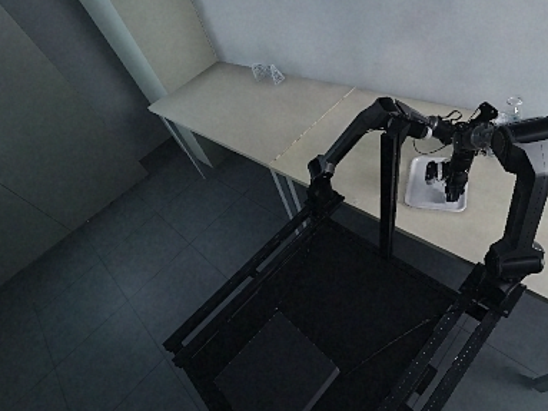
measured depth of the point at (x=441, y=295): 0.764 meters.
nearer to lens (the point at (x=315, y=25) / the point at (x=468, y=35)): The point at (x=468, y=35).
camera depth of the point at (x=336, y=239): 0.996 meters.
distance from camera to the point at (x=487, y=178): 0.965 meters.
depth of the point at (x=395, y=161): 0.598 meters.
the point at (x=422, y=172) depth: 1.064 meters.
